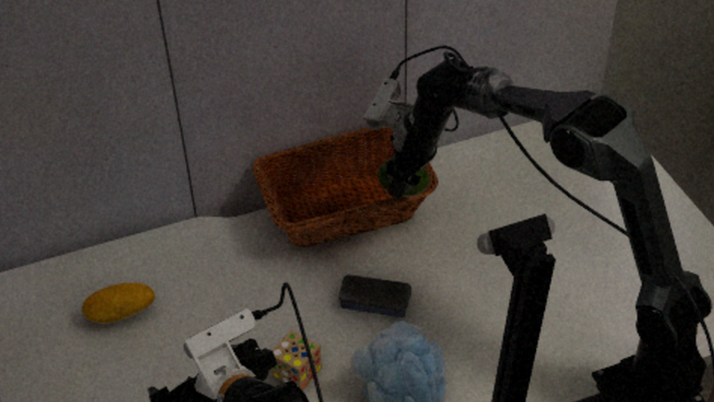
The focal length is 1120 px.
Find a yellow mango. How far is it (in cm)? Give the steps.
Position in the image: (142, 297)
Edges: (83, 313), (152, 290)
Span in the image = sqrt((152 - 83)^2 + (313 - 290)^2) = 73 px
Physical span: about 11.6 cm
Distance = focal length * physical span / span in the image = 1120 * 11.6 / 73 = 178.0 cm
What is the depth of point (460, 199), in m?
1.978
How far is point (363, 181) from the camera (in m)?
2.009
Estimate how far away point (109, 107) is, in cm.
175.6
